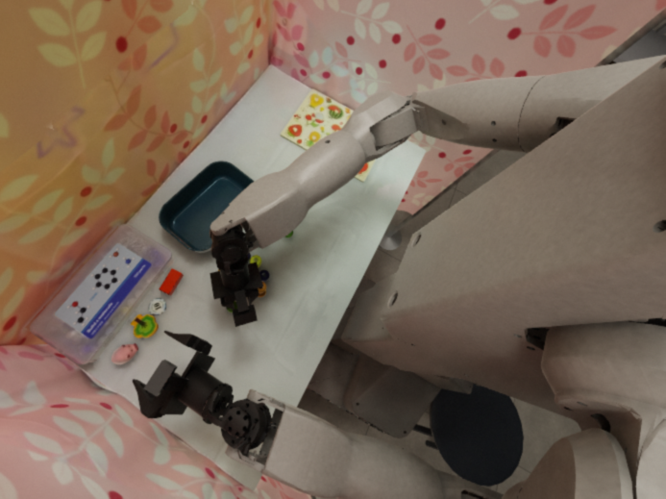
Can you estimate how wide the clear plastic kit box actually is, in metres? Answer in JSON.

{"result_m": 0.153}

Say how far the clear plastic kit box at pixel (99,306) is from the fruit puzzle board at pixel (298,117). [metres] Answer in JSON.

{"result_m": 0.748}

Please tell me the depth of the clear plastic kit box as seen from the camera. [metres] Answer in JSON.

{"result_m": 0.689}

